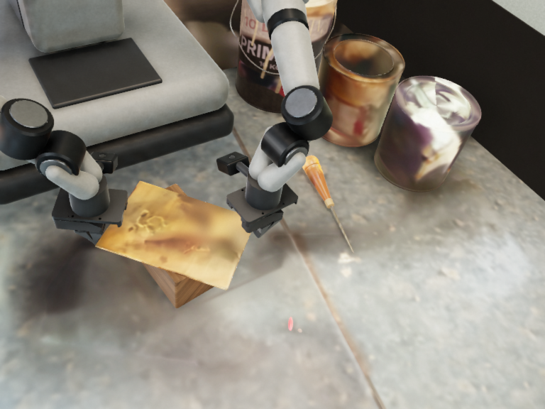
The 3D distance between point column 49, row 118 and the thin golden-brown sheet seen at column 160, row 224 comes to 27.6 centimeters.
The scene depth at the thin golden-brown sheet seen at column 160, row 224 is 91.6 centimeters.
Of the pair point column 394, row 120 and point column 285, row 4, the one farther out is point column 394, row 120.
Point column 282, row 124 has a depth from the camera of 79.1 centimeters.
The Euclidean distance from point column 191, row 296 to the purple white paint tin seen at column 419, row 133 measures 53.5 centimeters.
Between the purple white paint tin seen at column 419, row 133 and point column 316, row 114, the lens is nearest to point column 316, row 114.
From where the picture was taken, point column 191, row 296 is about 91.5 centimeters away.
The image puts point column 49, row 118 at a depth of 70.5 centimeters.
